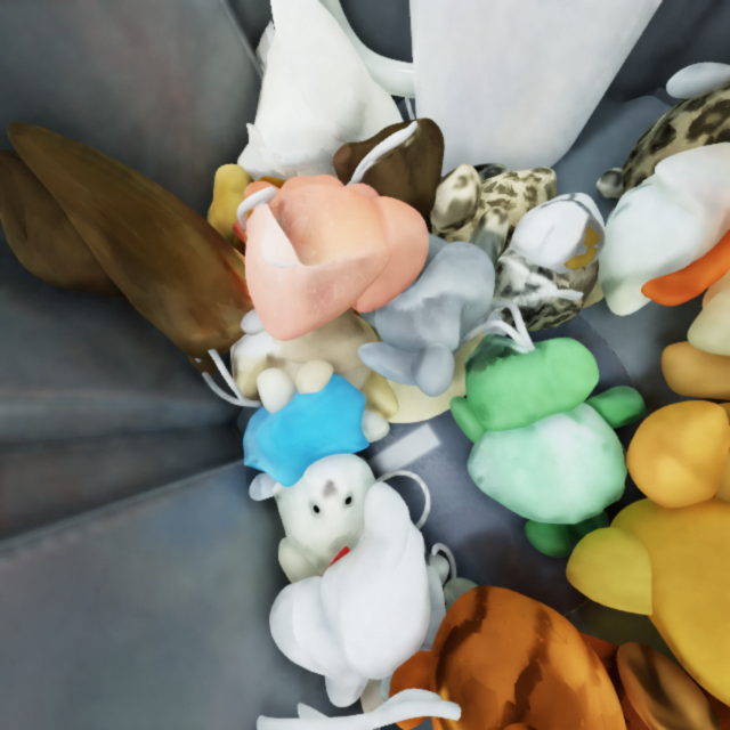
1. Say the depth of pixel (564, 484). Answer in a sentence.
The camera is 79 millimetres from pixel (564, 484).
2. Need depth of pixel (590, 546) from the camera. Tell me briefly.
Close to 70 millimetres.
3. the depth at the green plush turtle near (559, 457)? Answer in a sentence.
It's roughly 78 millimetres from the lens.
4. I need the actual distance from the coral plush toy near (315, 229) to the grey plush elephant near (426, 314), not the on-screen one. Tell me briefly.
approx 37 millimetres
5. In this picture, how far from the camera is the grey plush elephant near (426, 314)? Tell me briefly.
About 80 millimetres.
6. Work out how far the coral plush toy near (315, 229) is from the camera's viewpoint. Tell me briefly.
67 millimetres, roughly.
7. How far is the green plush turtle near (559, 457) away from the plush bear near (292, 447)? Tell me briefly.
Straight line: 77 millimetres.
